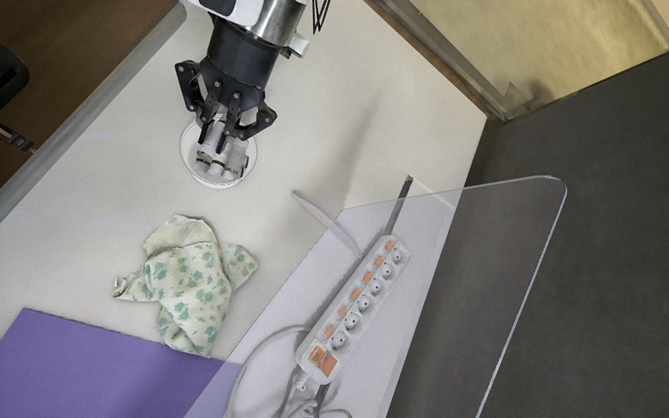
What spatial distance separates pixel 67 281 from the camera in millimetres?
394

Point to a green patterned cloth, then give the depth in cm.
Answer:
[196, 315], 41.2 cm

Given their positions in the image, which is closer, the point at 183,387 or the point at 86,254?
the point at 86,254

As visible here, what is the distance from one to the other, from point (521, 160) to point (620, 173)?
0.221m

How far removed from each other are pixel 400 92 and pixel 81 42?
1228 mm

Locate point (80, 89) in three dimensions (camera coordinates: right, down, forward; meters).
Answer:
(-0.950, -0.447, 1.014)

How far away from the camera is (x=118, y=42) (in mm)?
1083

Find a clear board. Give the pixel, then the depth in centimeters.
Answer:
[448, 322], 21.1 centimeters

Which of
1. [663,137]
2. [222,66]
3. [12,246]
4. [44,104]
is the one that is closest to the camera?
[222,66]

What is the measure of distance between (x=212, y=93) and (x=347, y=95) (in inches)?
14.05

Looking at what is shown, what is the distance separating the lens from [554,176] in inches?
22.90

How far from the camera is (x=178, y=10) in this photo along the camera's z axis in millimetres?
507

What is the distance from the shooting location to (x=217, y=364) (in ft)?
1.493

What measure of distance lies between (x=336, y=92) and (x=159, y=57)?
34.3cm

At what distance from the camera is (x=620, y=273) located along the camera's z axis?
1.327ft

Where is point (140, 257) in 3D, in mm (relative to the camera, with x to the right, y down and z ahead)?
(-308, 76, 433)

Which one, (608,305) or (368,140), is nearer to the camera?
(608,305)

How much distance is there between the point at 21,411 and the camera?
1.176 feet

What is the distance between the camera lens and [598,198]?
1.594 ft

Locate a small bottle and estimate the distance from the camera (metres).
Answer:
[210, 147], 0.397 metres
